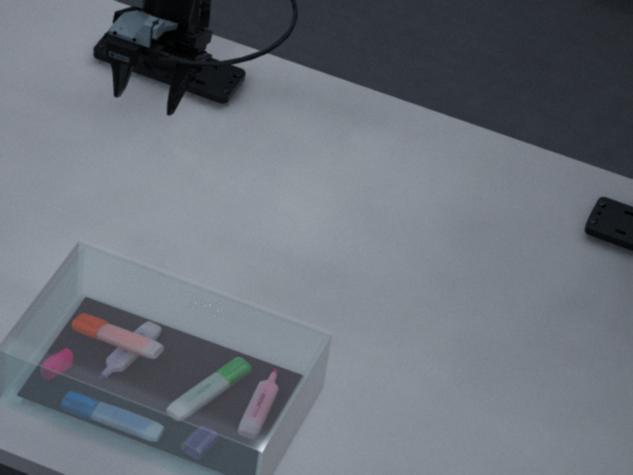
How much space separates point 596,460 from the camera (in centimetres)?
247.0

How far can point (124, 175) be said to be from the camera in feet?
8.99

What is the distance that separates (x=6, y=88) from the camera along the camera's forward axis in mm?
2839

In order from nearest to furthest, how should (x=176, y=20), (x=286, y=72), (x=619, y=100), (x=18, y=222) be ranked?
(x=176, y=20)
(x=18, y=222)
(x=286, y=72)
(x=619, y=100)

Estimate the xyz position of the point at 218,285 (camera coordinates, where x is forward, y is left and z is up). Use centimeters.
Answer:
(261.1, 11.8, -5.8)

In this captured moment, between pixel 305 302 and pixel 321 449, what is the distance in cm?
23.5

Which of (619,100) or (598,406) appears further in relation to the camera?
(619,100)

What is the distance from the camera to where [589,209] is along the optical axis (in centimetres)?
279.0

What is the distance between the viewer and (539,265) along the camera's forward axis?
2700 mm

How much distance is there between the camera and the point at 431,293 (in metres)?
2.64

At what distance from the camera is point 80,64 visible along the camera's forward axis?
9.490 feet

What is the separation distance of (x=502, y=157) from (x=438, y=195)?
0.404ft

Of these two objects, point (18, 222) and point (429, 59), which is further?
point (429, 59)

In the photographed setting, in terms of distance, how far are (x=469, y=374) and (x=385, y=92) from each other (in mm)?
1651

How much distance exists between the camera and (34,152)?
2.75m

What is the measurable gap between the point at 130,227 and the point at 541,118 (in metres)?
1.62

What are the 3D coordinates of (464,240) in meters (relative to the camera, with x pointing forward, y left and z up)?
(2.720, -0.186, -0.004)
